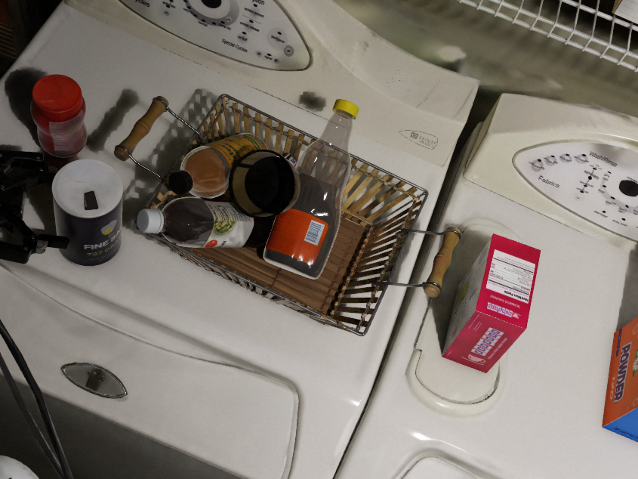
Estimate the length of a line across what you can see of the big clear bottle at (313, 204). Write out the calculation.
True size ≈ 23.3 cm
Edges: (289, 271), (348, 113)
Apparent size = √((348 − 289)² + (271 − 113)²) = 169 px
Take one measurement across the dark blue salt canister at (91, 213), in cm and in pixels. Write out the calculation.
True size ≈ 8.2 cm
Edges: (54, 213), (122, 213)
Apparent size = 122 − 54 = 68 px
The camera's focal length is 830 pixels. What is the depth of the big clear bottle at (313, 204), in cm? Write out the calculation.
Depth = focal length × true size / apparent size = 830 × 23.3 / 169 = 114.4 cm
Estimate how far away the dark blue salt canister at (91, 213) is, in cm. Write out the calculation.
Depth = focal length × true size / apparent size = 830 × 8.2 / 68 = 100.1 cm
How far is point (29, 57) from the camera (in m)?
1.268
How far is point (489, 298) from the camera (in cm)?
103.4
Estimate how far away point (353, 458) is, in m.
1.103
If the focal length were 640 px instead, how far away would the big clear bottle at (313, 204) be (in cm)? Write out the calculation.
Depth = focal length × true size / apparent size = 640 × 23.3 / 169 = 88.2 cm
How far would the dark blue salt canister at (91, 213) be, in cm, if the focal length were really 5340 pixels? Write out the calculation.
Depth = focal length × true size / apparent size = 5340 × 8.2 / 68 = 643.9 cm
